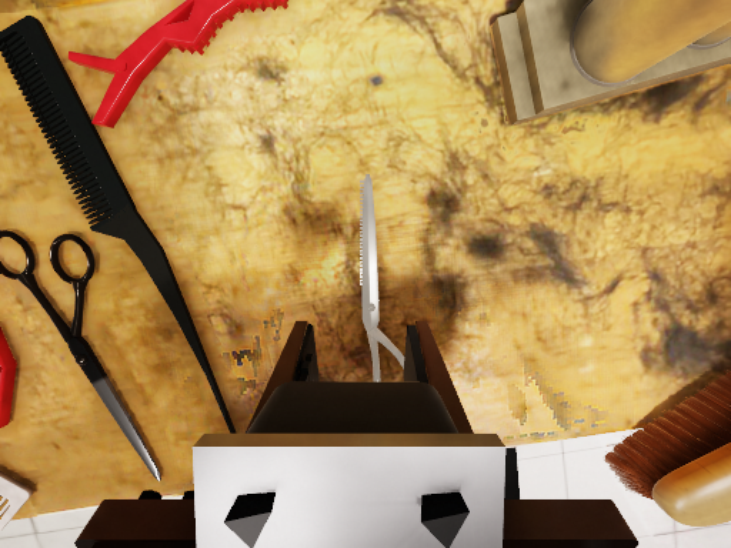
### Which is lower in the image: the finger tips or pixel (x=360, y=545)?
pixel (x=360, y=545)

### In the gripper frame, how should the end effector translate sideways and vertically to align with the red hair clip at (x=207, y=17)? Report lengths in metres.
0.073 m to the left / 0.116 m up

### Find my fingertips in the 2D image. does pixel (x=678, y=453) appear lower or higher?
lower

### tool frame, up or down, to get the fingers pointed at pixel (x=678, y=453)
down

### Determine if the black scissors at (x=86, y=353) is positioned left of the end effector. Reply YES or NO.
YES

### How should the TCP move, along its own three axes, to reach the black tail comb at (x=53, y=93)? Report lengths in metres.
0.153 m to the left / 0.085 m up / 0.090 m forward

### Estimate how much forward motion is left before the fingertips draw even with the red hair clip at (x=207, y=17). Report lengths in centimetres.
9.8 cm

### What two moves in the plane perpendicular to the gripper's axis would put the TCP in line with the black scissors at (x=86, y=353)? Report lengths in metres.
0.152 m to the left / 0.040 m down

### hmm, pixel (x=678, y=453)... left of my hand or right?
right

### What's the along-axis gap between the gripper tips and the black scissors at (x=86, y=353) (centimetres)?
4.3 cm

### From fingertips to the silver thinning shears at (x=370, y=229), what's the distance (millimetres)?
72 mm

